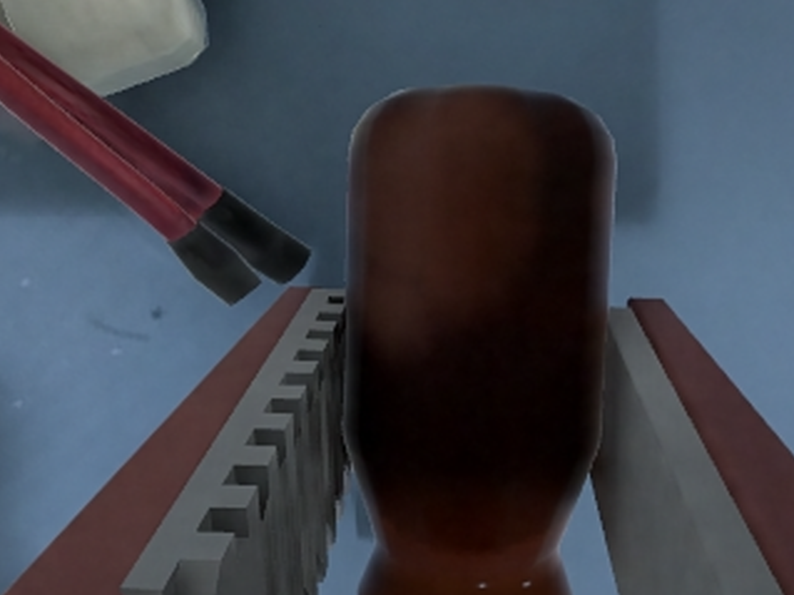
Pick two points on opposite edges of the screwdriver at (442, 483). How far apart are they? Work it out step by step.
Real span ≈ 2.1 cm
Endpoints: (355, 479), (582, 491)
Span in pixels = √((582 - 355)² + (491 - 479)²) = 227 px
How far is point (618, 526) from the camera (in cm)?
5.9
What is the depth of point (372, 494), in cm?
6.5
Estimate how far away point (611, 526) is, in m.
0.06
